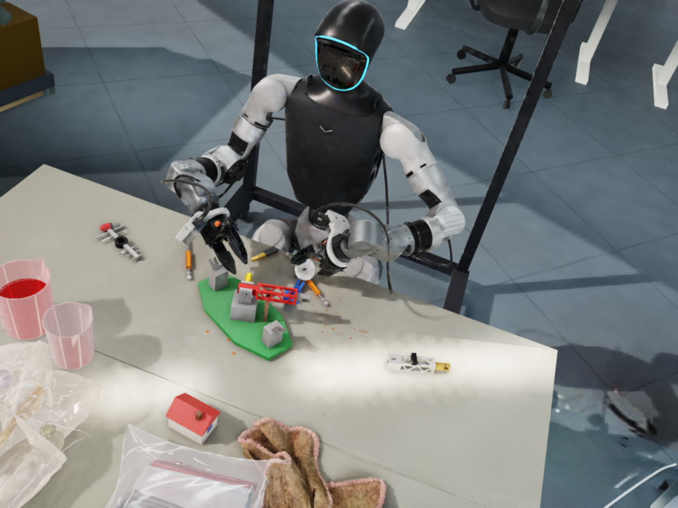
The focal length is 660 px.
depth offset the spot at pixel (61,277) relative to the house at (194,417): 0.2 meters
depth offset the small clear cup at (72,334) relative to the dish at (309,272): -0.2 meters
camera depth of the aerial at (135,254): 1.3 meters
